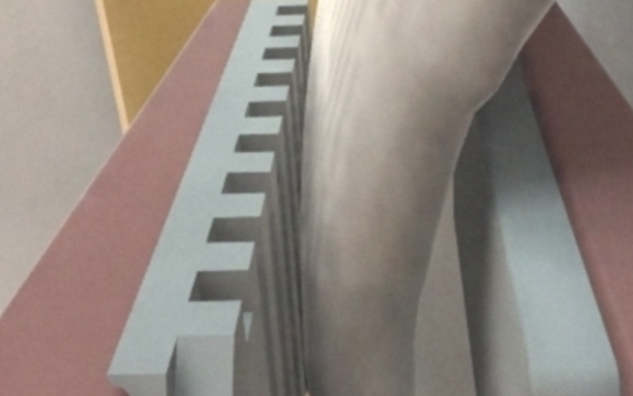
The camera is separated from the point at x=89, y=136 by 29.2 cm.
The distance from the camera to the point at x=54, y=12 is 28.0 cm.
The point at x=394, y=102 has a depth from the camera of 4.0 cm.
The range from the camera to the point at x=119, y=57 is 23.9 cm.
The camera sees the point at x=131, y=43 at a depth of 23.9 cm.
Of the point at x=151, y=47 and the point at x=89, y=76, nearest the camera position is the point at x=151, y=47.
